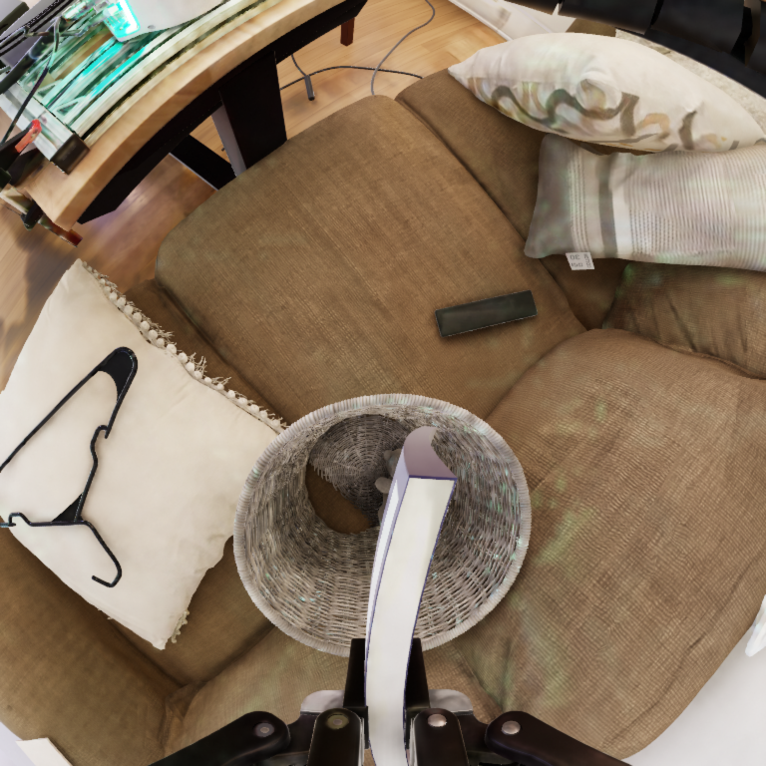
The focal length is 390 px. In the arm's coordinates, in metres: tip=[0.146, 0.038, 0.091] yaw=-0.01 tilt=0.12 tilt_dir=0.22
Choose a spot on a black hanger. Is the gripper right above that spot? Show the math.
Black hanger: pixel (122, 374)
Where the gripper would land: (372, 590)
Gap right in the image ≈ -0.275 m
Gap up in the image ≈ 0.115 m
Image right, in the arm's axes = (cos(yaw), sin(yaw)) = (cos(-0.01), sin(-0.01)) = (1.000, -0.010)
Image up, in the arm's axes = (-sin(yaw), cos(yaw)) = (0.010, 1.000)
Move = gap right * image right + gap up * image up = -0.275 * (1.000, -0.010) + 0.115 * (0.010, 1.000) = (-0.274, 0.118) m
Goal = tip + move = (0.146, 0.038) + (-0.274, 0.118) = (-0.128, 0.156) m
Length of the move = sqrt((-0.274)^2 + 0.118^2) = 0.298 m
Lined up (within 0.02 m)? 0.298 >= 0.02, so no
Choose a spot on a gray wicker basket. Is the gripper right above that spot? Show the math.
Gray wicker basket: pixel (278, 467)
Where the gripper would land: (372, 590)
Gap right in the image ≈ -0.077 m
Gap up in the image ≈ 0.018 m
Image right, in the arm's axes = (cos(yaw), sin(yaw)) = (cos(-0.01), sin(-0.01)) = (1.000, -0.010)
Image up, in the arm's axes = (-sin(yaw), cos(yaw)) = (0.010, 1.000)
Move = gap right * image right + gap up * image up = -0.077 * (1.000, -0.010) + 0.018 * (0.010, 1.000) = (-0.077, 0.019) m
Goal = tip + move = (0.146, 0.038) + (-0.077, 0.019) = (0.069, 0.057) m
Length of the move = sqrt((-0.077)^2 + 0.019^2) = 0.079 m
Lined up (within 0.02 m)? 0.079 >= 0.02, so no
